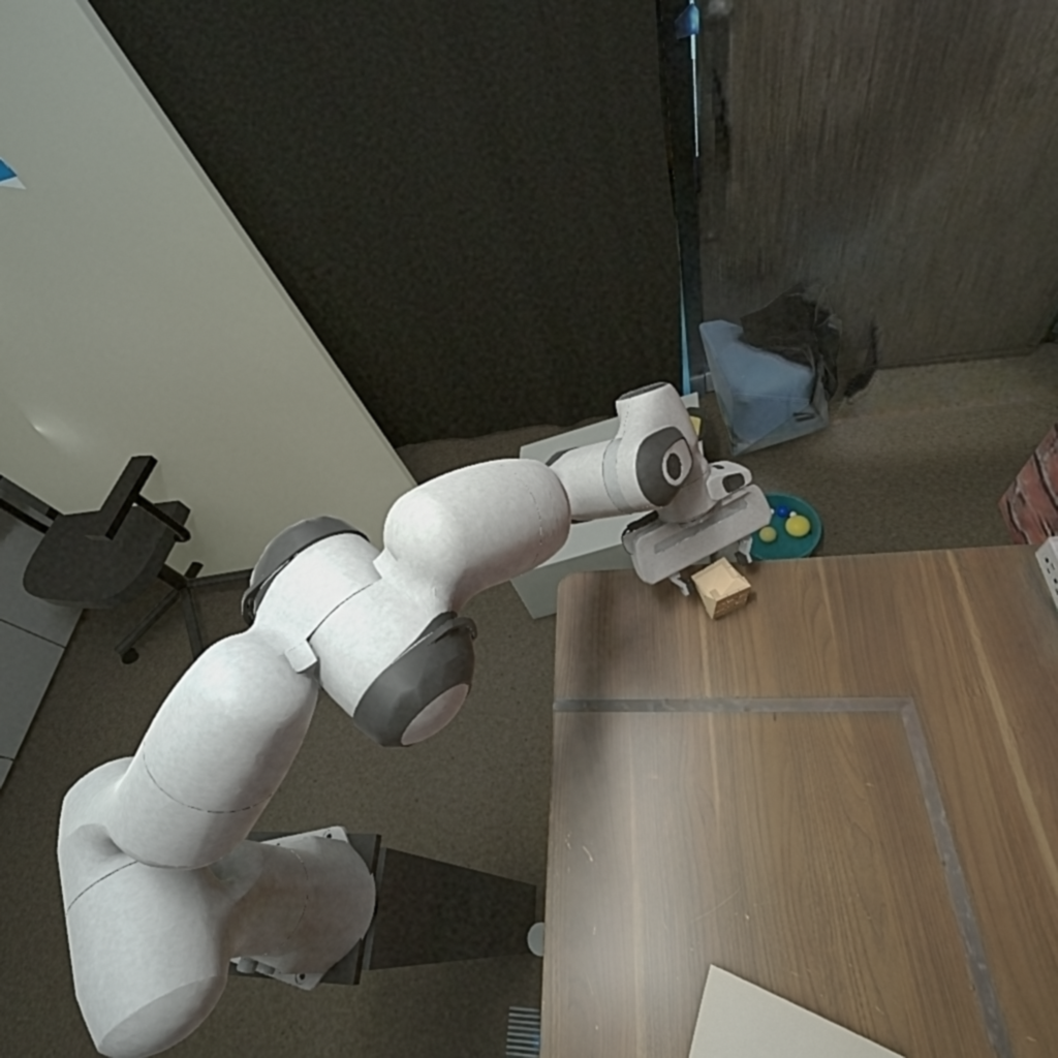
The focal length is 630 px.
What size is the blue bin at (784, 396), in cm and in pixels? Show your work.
True span ≈ 42.6 cm
Edge pixels: (762, 309), (801, 435)
Apparent span = √((801 - 762)² + (435 - 309)²) = 132 px
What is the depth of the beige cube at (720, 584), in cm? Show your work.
True span ≈ 7.6 cm
Edge pixels: (709, 566), (735, 609)
Apparent span = √((735 - 709)² + (609 - 566)²) = 50 px
Distance from the camera = focal length × true span / apparent span = 630 × 7.6 / 50 = 95.8 cm
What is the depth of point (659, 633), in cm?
93.8
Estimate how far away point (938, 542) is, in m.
1.78
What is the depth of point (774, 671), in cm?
86.9
